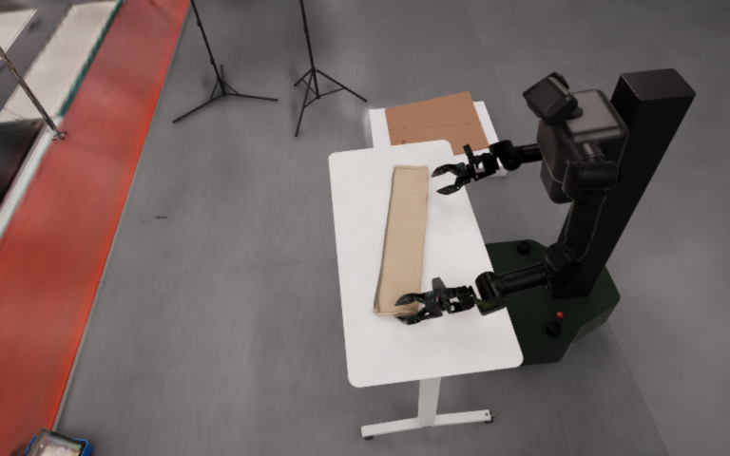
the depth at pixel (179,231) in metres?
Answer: 3.21 m
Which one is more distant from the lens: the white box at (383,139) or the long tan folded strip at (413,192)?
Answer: the white box
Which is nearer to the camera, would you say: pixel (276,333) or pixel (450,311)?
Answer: pixel (450,311)
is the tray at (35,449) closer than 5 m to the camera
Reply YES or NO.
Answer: YES
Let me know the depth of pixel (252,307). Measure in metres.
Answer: 2.79 m
